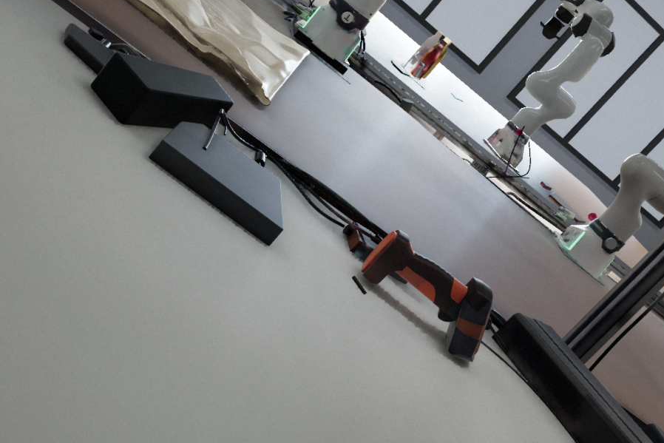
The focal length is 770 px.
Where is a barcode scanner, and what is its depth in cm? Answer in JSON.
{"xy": [393, 248], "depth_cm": 99.6}
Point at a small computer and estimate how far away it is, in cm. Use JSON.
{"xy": [237, 186], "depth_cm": 89.4}
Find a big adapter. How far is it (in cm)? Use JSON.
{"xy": [151, 84], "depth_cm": 88.1}
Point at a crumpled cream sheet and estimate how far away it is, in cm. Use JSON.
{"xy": [251, 41], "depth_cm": 157.3}
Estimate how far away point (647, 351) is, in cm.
202.2
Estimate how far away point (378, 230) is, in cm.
110.1
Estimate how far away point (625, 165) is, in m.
2.352
